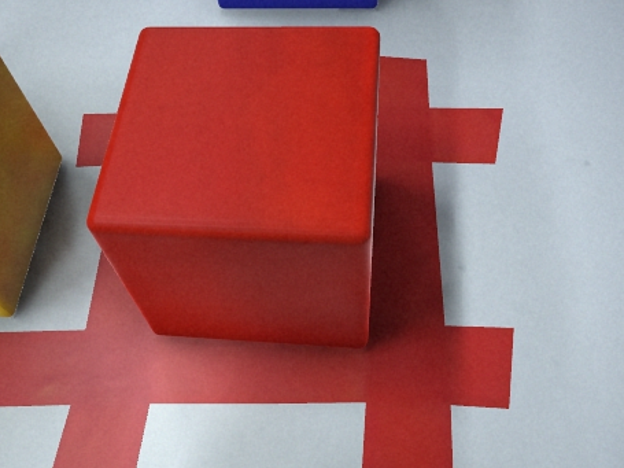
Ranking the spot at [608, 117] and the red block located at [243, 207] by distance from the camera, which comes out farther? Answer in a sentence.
Depth comparison of the spot at [608, 117] and the red block located at [243, 207]: the farther is the spot at [608, 117].
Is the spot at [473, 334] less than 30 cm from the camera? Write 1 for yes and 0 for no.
1
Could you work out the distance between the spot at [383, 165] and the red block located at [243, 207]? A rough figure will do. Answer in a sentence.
The real-world distance between the spot at [383, 165] and the red block located at [243, 207] is approximately 7 cm.
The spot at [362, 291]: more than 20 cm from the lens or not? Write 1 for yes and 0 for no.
0
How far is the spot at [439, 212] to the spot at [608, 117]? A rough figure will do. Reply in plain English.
Straight-line distance, the spot at [439, 212] to the spot at [608, 117]: 5 cm.
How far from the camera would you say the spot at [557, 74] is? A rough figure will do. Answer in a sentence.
Looking through the camera, the spot at [557, 74] is about 19 cm away.
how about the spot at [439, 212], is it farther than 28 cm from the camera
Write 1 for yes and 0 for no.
0
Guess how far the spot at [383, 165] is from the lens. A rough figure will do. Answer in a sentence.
The spot at [383, 165] is at a depth of 18 cm.
